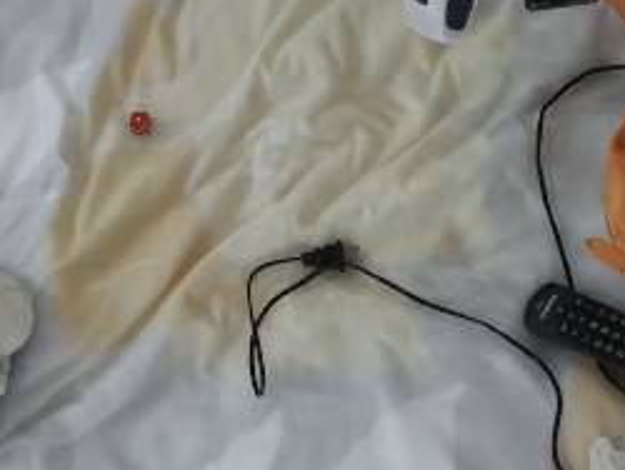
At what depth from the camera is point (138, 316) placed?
3275 mm

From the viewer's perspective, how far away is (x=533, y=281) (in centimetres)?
327.3

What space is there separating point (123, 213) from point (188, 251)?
64 millimetres

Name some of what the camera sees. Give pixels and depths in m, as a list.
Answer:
- black cord (331,251): 3.287 m

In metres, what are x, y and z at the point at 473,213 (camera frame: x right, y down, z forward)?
(0.136, -0.018, 3.303)

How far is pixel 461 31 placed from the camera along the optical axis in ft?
9.921

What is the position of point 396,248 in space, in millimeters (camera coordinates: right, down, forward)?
(71, 12, 3300)

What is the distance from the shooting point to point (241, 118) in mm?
3336

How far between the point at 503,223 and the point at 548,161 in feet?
0.215

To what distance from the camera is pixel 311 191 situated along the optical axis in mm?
3308

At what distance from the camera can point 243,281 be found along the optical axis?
3283 millimetres

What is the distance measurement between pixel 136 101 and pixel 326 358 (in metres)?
0.296

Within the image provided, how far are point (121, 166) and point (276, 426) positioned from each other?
276 mm

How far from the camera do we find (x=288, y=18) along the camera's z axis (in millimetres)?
3378

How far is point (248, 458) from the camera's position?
322.3 centimetres
